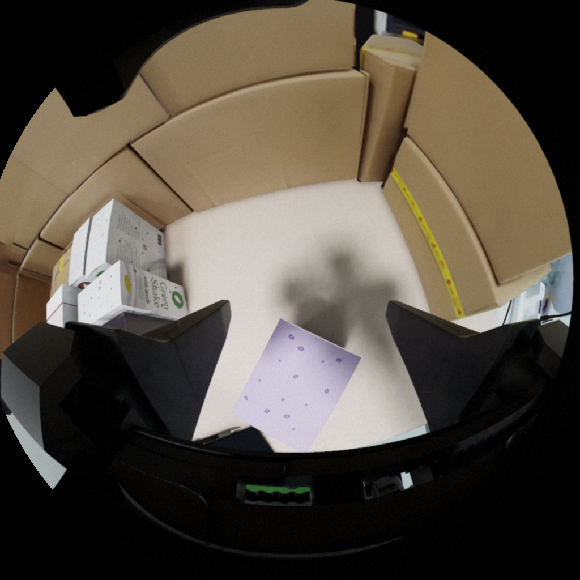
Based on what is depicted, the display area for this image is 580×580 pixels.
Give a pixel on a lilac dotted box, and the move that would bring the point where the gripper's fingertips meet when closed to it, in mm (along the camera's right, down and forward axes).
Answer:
(270,397), offset (-30, 91, 71)

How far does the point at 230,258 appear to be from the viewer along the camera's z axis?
15.07 inches

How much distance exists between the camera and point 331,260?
35.3cm

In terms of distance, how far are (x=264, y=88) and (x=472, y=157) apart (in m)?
0.254

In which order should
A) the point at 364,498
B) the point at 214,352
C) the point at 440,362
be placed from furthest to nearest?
the point at 214,352 > the point at 440,362 > the point at 364,498

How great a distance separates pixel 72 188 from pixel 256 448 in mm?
579

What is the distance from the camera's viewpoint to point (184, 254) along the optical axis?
403 millimetres

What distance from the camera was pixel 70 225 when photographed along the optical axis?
0.270 metres

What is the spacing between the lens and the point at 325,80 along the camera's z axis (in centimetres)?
17.4

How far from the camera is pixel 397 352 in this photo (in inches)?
11.98

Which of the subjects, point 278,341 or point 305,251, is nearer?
point 278,341

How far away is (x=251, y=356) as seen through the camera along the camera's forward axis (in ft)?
1.110

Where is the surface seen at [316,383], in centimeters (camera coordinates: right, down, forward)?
(2.4, 8.5, 18.1)

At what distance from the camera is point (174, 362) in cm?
6.0

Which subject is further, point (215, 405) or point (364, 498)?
point (215, 405)

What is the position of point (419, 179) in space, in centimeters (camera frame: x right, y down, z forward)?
(18.4, -15.8, 23.7)

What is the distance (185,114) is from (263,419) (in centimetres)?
37.6

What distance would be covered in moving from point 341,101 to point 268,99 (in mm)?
100
